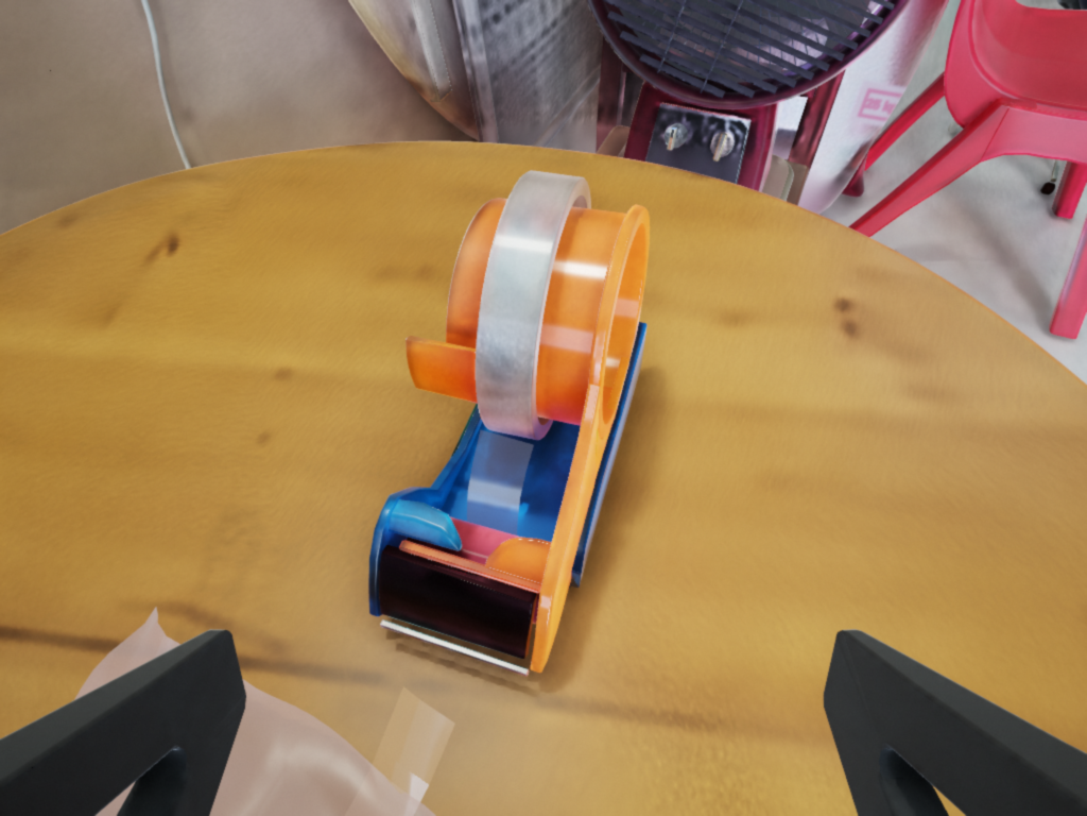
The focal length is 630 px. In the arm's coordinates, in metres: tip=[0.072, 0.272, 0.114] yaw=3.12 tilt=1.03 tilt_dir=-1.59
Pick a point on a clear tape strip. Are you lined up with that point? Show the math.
Clear tape strip: pixel (416, 740)
Where the gripper would land if it went straight down: (546, 775)
Error right in the picture ≈ -0.035 m
Error up in the picture ≈ 0.006 m
Picture right, in the arm's axes = (cos(yaw), sin(yaw)) = (cos(3.12), sin(3.12)) = (-1.000, 0.022)
Picture up, in the arm's axes = (-sin(yaw), cos(yaw)) = (-0.022, -1.000)
Move = error right × picture right + error up × picture up = -0.035 × (-1.000, 0.022) + 0.006 × (-0.022, -1.000) = (0.035, -0.007) m
New position = tip + move = (0.072, 0.272) + (0.035, -0.007) = (0.107, 0.265) m
Distance to move = √(0.035² + (-0.007)²) = 0.036 m
Lined up (within 0.02 m)? 0.036 ≥ 0.02, so no
